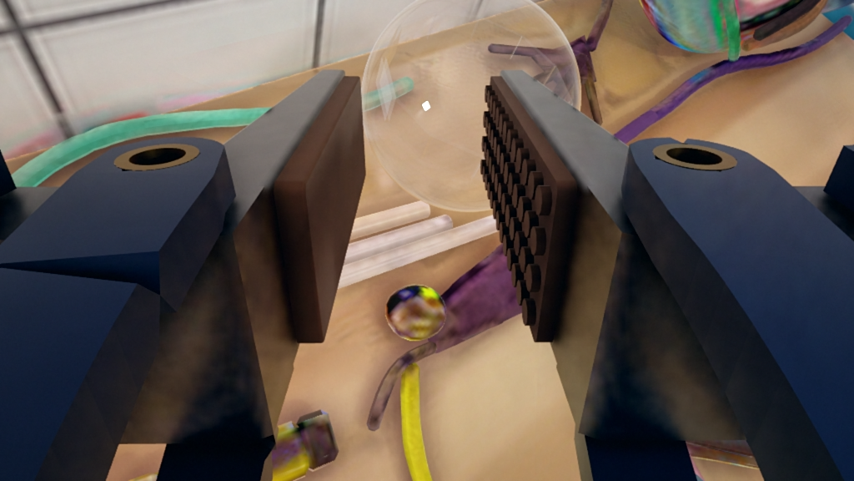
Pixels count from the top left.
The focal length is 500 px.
gripper advance to level with the clear ball at column 434, row 198 = 0.06 m
forward gap from the jaw tips along the tool axis to the long yellow rod at column 409, row 402 = 0.02 m
gripper-frame in-plane gripper move to the long yellow rod at column 409, row 402 = Left: 0.00 m, then down: 0.10 m
the glue stick at column 361, row 266 vertical alignment error from the gripper's centerline, hand camera = Down: 0.07 m
fingertip proximity the mint green pipe cleaner at column 42, row 168 or the long purple cord at column 705, row 77 = The mint green pipe cleaner
